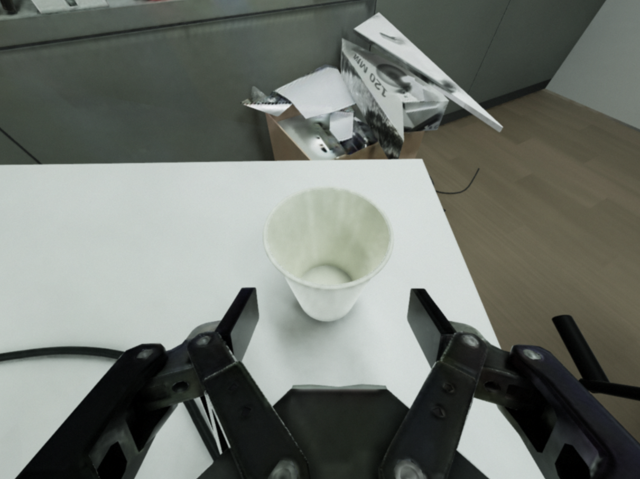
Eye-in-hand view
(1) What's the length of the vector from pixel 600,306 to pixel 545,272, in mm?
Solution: Roughly 215 millimetres.
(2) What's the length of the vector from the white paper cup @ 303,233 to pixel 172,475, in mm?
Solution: Roughly 202 millimetres.
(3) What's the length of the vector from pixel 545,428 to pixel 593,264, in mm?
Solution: Roughly 1579 millimetres.
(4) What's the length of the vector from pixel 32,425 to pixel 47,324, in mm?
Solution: Roughly 88 millimetres.
